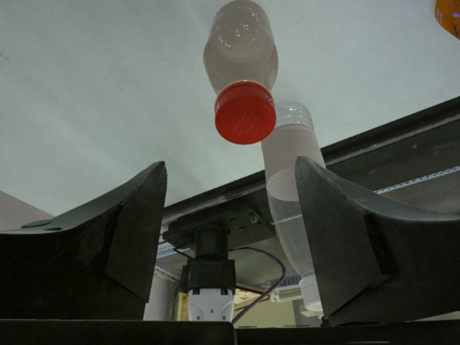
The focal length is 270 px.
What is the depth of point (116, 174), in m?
0.437
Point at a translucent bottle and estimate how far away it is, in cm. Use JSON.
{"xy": [253, 48], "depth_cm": 19.0}
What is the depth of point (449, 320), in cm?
7.0
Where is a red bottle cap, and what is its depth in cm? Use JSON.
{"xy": [237, 120], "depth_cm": 17.2}
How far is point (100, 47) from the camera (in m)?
0.284
